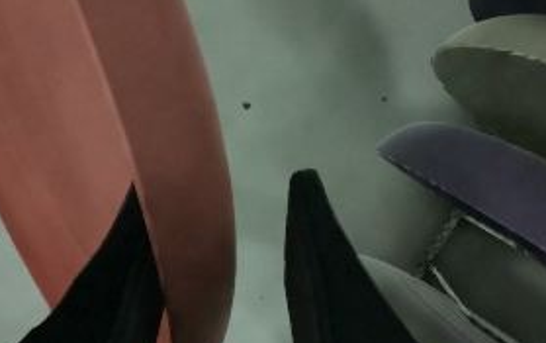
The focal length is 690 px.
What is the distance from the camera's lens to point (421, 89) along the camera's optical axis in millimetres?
385

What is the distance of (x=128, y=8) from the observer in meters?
0.10

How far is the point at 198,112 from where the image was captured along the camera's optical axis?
0.357 ft

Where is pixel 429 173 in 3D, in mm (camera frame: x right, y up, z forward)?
(52, 0, 229)

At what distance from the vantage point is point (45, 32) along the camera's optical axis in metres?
0.20

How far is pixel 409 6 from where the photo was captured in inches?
15.03

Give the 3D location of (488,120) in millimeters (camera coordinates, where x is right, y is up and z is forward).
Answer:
(110, 27, 355)

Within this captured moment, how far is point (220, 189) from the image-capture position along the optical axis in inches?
4.61

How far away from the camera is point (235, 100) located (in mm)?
407

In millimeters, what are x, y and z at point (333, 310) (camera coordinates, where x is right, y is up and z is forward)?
(9, -20, 102)

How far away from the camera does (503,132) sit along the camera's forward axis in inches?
14.20

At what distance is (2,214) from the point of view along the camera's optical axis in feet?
0.86

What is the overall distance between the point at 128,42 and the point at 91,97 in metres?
0.10
